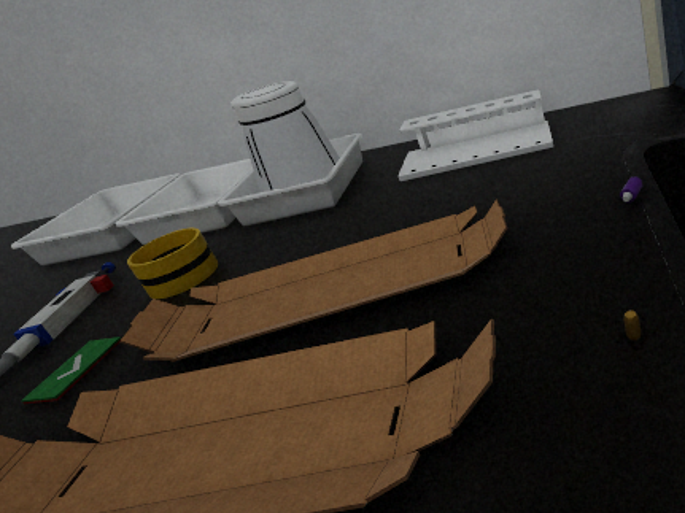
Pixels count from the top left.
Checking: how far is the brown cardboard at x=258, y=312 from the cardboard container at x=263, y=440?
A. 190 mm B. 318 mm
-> A. 190 mm
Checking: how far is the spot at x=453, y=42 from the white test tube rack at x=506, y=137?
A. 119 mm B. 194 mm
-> B. 194 mm
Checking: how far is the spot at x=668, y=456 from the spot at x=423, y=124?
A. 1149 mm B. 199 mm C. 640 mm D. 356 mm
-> C. 640 mm
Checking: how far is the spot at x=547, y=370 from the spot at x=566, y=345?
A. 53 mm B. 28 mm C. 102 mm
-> B. 28 mm
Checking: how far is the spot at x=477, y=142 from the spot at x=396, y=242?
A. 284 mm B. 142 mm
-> A. 284 mm
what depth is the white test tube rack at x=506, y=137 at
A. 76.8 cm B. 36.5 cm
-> A. 76.8 cm
